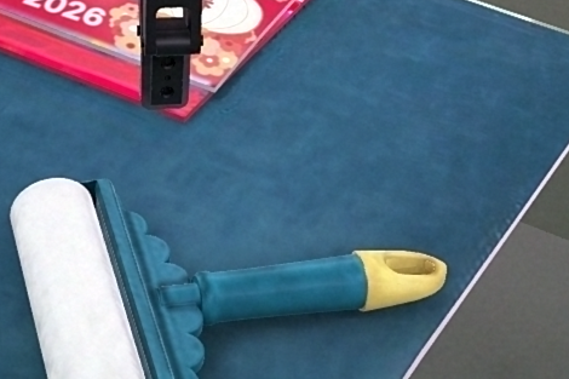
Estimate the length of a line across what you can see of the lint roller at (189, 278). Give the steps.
Actual size ≈ 21.7 cm
Opposite edges: (24, 278), (445, 278)
Size in pixels = 445 - 24 = 421 px
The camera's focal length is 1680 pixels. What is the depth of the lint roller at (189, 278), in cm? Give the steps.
Distance from the camera = focal length · actual size / size in pixels = 1680 · 21.7 / 421 = 86.6 cm
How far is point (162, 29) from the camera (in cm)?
72.2
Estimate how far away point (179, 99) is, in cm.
75.9
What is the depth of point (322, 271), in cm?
85.3
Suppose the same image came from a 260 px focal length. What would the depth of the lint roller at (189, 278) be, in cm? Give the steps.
Distance from the camera = focal length · actual size / size in pixels = 260 · 21.7 / 421 = 13.4 cm
